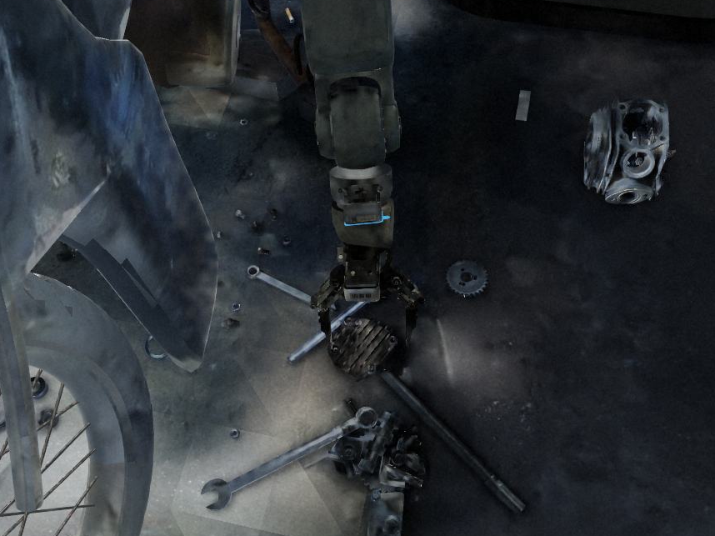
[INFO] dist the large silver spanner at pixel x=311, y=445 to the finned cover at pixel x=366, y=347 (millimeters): 157
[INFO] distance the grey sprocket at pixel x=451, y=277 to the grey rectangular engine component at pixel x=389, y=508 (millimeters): 344
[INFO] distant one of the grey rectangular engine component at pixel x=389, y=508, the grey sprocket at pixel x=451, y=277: grey sprocket
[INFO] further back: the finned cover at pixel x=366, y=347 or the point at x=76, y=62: finned cover at pixel x=366, y=347
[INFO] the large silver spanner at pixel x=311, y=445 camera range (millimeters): 952
